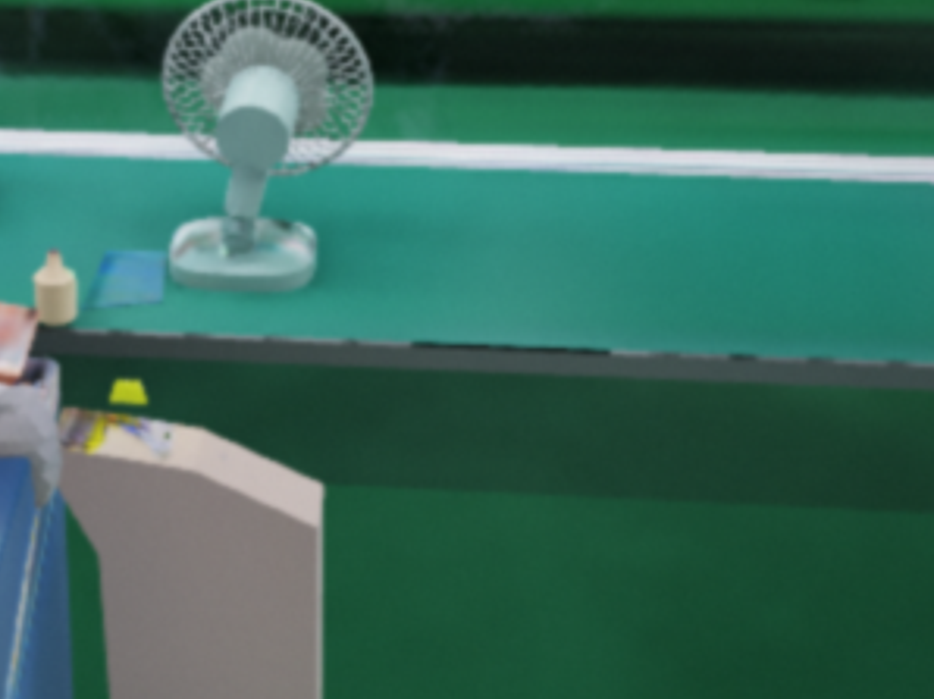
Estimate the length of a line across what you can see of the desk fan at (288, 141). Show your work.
Physical span ≈ 19.4 cm
Endpoints: (188, 141), (356, 141)
Apparent span = 356 - 188 = 168 px
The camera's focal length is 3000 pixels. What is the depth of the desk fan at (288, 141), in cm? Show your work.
Depth = focal length × physical span / apparent span = 3000 × 19.4 / 168 = 346.4 cm
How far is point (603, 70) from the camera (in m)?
3.872
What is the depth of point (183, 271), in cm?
336.6
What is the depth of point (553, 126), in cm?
372.3
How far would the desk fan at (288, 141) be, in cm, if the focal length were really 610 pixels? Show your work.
Depth = focal length × physical span / apparent span = 610 × 19.4 / 168 = 70.4 cm
